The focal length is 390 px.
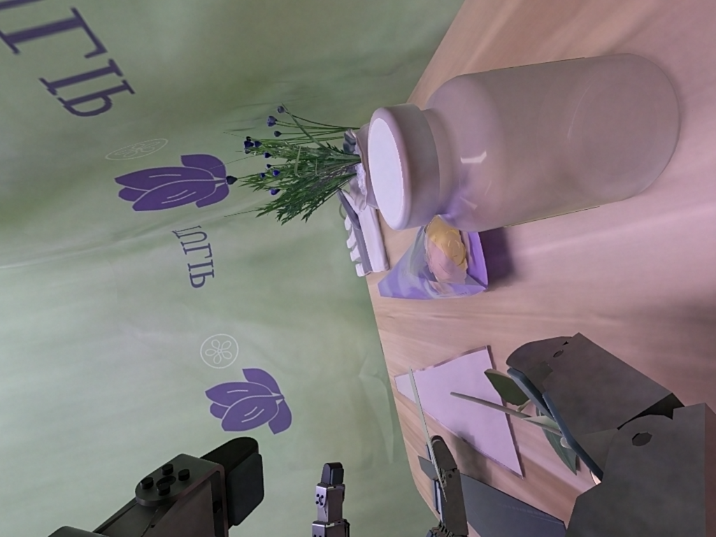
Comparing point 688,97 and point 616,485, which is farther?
point 688,97

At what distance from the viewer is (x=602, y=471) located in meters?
0.094

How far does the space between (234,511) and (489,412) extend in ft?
0.952

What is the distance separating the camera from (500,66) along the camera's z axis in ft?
0.844

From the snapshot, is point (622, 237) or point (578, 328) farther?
point (578, 328)

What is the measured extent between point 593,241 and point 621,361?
13.0cm

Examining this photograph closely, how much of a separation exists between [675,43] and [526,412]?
0.864 feet

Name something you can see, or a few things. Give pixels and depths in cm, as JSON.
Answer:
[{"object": "yellow rose", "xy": [514, 396], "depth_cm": 27.9}, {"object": "pale pink bouquet sleeve", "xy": [430, 397], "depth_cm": 55.8}, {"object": "translucent jar", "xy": [551, 168], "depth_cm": 14.5}, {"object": "purple bouquet sleeve", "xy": [406, 279], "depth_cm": 49.2}, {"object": "flower pot", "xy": [326, 156], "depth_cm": 40.0}]

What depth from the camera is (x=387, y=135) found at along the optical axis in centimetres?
14.9

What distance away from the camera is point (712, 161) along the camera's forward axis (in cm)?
14.9

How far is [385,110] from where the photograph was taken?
0.148 m

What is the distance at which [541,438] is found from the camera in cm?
30.6

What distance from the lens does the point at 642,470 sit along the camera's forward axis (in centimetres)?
7.1

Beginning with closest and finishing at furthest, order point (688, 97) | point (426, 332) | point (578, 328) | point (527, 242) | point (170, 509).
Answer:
point (170, 509) < point (688, 97) < point (578, 328) < point (527, 242) < point (426, 332)

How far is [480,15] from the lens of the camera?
26.5 cm

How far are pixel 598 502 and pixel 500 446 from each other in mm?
336

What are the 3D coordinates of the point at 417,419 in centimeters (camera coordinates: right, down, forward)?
(10.1, 25.6, 67.0)

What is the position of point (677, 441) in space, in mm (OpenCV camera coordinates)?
(57, 31, 70)
